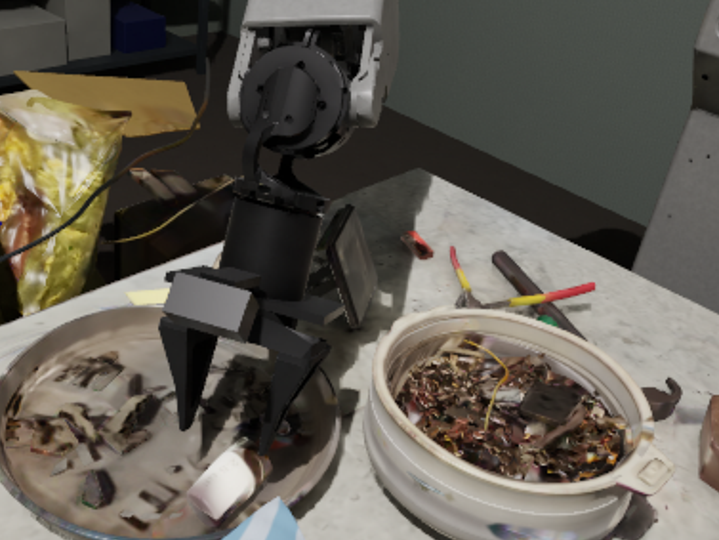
[request] Does the white capacitor at (218,485) appear closer to the camera than the grey square plate at (349,247) in this picture? Yes or no?
[reply] Yes.
[request] Is the cream-white bowl at (506,502) in excess of 30 centimetres from the lens? Yes or no?
[reply] Yes.
[request] Estimate the camera's range to the surface at (470,298). Answer in centimetres.
[reply] 77.4 centimetres.
[request] Can you tell how far the surface at (206,352) is from the camera, in centimetres?
[reply] 53.8 centimetres.
